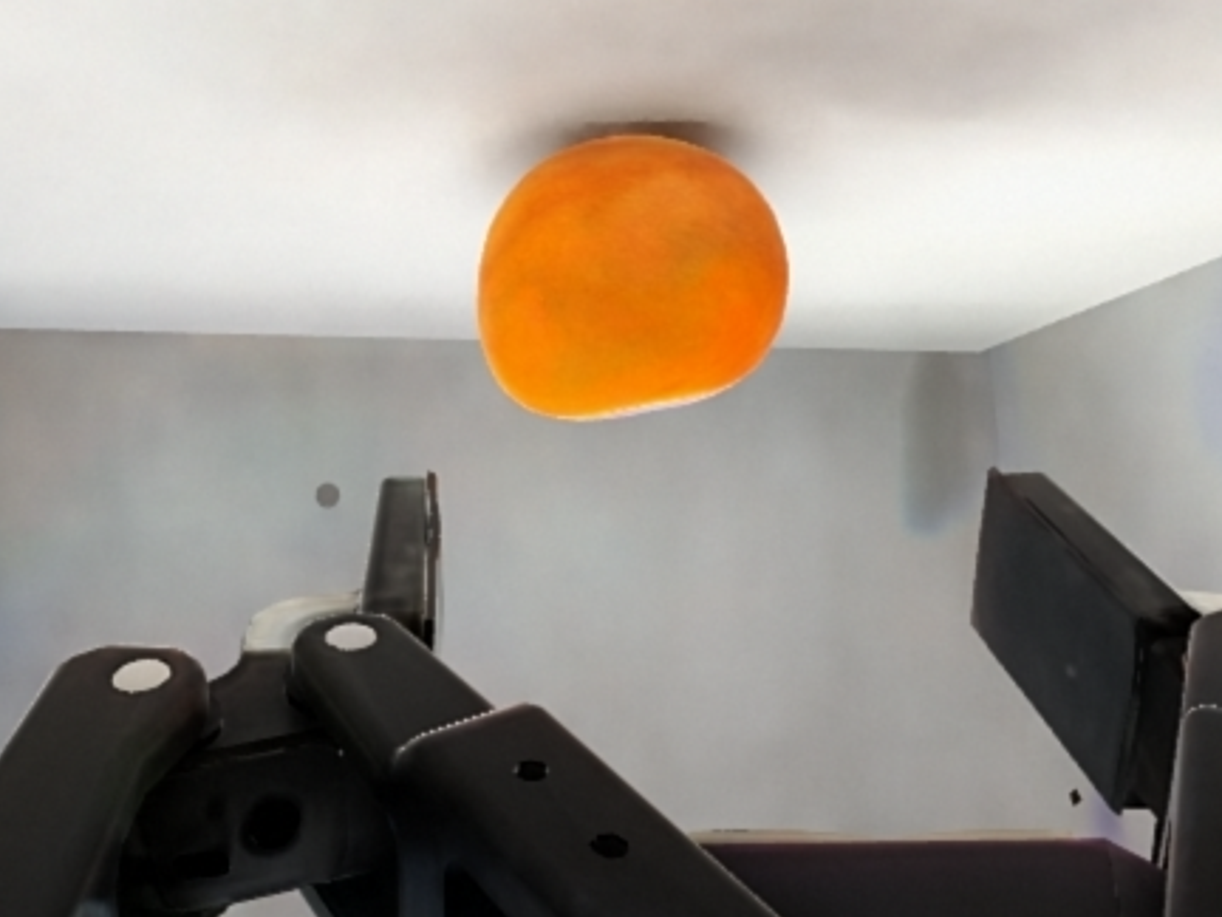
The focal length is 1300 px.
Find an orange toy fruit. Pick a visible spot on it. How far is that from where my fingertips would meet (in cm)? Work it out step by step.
Where the fingertips would meet: at (696, 521), depth ~ 17.1 cm
Orange toy fruit: at (595, 273), depth ~ 20.6 cm
Forward = object depth - fingertip depth = 20.6 - 17.1 = 3.5 cm
Right of the fingertips ~ -0.9 cm
Down from the fingertips ~ -3.3 cm
Straight-line distance = sqrt(forward**2 + right**2 + down**2) = sqrt(3.5**2 + (-0.9)**2 + (-3.3)**2) = 4.9 cm
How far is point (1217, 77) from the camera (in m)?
0.21
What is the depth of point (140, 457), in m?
0.40
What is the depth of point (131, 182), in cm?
26.5
